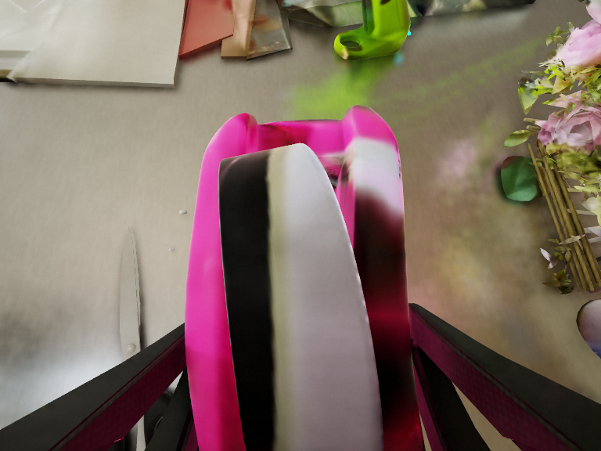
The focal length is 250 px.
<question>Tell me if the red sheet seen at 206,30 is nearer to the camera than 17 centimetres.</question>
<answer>no</answer>
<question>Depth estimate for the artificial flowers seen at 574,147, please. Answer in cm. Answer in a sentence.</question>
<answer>The artificial flowers seen at 574,147 sits 23.8 centimetres from the camera.</answer>
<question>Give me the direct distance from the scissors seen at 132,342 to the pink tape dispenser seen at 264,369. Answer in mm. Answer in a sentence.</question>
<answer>The real-world distance between the scissors seen at 132,342 and the pink tape dispenser seen at 264,369 is approximately 227 millimetres.</answer>
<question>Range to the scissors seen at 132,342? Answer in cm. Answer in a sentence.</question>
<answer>The estimated depth of the scissors seen at 132,342 from the camera is 20.5 centimetres.</answer>
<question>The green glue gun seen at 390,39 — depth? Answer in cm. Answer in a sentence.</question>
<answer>The green glue gun seen at 390,39 appears at a camera distance of 31.7 centimetres.</answer>
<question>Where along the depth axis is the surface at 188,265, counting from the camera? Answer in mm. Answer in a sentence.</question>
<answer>The surface at 188,265 has a depth from the camera of 72 millimetres.</answer>
